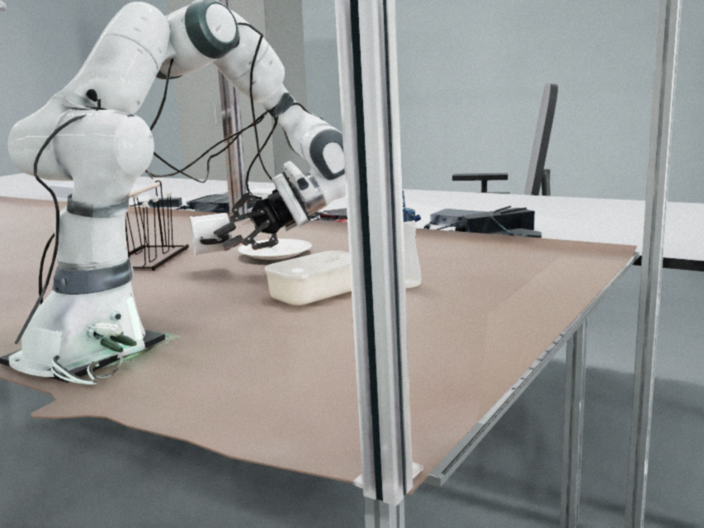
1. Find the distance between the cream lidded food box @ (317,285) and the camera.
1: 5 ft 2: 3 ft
1
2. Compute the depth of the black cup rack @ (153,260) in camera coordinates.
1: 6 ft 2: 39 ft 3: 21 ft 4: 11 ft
1
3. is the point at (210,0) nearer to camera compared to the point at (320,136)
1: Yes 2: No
1
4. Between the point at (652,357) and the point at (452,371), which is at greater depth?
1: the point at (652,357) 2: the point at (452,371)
1
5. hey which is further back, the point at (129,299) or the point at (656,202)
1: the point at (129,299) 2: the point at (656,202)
2
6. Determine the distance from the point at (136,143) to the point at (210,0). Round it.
1 ft
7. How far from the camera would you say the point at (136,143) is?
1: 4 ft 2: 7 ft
1
